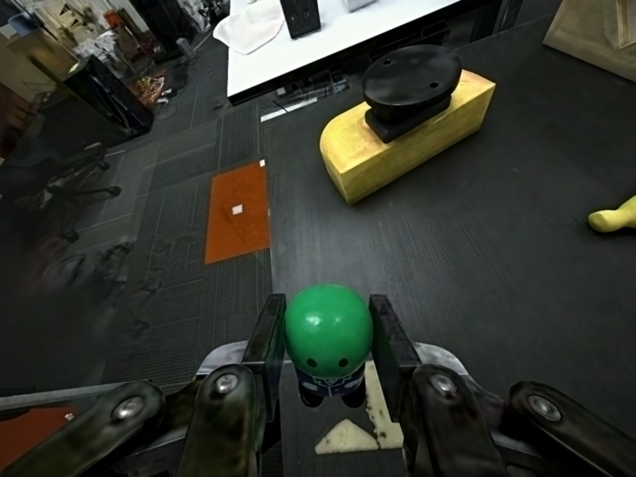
Please report the distance between the lens and the toy banana at (625,215). Report lengths in m. Answer: 0.152 meters.
Is the yellow block at (431,104) in excess of 0.3 meters from the lens? Answer: No.
Depth estimate for the flat white bag at (248,23), please. Report lengths in m. Answer: 0.714 meters.
Along the viewing direction, how far away is the green-headed toy figurine at (325,356)? Report lengths in m. Answer: 0.073 meters.
Do you think the surface at (343,404) or the surface at (281,266) is closer to the camera? Answer: The surface at (343,404).
Now find how far the toy banana at (625,215) is from the yellow block at (431,104). Report lengths in m. Answer: 0.145 meters.
Find the real distance, not the image one, between the surface at (281,266) and the flat white bag at (248,23). Report lengths in m. Answer: 0.861 meters.
